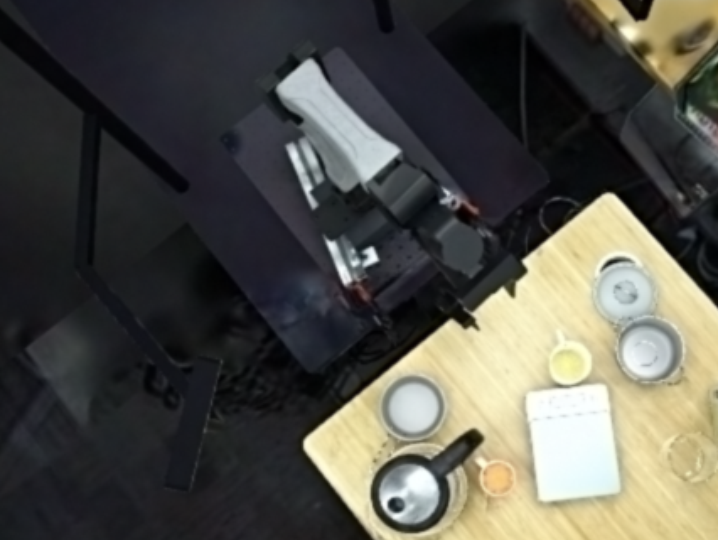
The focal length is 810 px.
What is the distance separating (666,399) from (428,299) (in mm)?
739

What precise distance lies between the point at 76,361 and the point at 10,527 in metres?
0.49

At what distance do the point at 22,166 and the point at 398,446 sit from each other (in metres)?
1.72

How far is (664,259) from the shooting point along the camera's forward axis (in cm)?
145.8

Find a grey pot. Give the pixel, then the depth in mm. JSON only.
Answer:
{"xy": [656, 341], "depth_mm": 1422}

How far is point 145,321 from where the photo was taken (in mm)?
2458

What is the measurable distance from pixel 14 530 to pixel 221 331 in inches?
31.34

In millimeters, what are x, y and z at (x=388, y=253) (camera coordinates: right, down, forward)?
(59, -29, 1553)

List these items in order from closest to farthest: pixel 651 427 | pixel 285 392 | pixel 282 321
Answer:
pixel 651 427
pixel 282 321
pixel 285 392

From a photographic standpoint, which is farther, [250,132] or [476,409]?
[250,132]

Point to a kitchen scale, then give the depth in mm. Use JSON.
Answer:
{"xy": [563, 424], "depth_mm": 1390}

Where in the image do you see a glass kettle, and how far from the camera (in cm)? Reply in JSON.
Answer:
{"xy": [413, 507], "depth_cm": 120.3}

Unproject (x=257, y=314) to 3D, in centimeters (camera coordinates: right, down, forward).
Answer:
(-28.9, 13.3, 240.5)

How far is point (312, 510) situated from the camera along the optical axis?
223.8 centimetres

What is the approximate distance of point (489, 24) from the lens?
2.50m

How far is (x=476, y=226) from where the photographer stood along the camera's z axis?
5.082 feet

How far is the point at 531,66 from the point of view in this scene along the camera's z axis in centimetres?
244.5

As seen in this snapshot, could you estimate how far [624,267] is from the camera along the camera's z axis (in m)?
1.46

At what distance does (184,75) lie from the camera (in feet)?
5.68

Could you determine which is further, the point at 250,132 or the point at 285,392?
the point at 285,392

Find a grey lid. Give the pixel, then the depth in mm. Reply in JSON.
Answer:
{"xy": [609, 292], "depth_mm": 1450}
